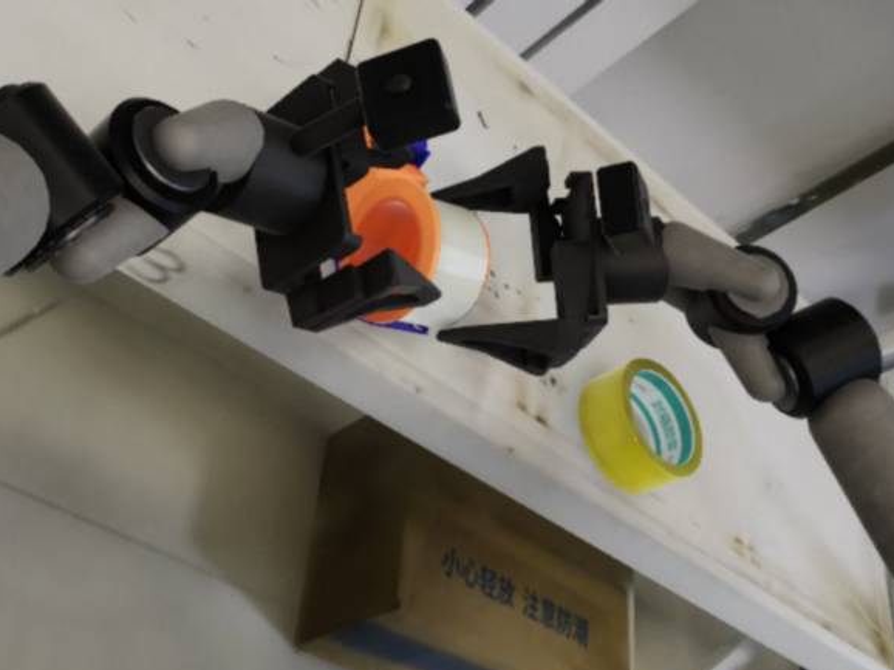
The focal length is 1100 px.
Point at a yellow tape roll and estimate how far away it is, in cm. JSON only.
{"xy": [600, 437], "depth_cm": 80.9}
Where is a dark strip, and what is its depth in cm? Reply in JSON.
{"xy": [835, 181], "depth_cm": 121.6}
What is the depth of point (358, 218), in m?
0.698
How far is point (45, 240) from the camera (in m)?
0.430
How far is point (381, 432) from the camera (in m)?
1.240
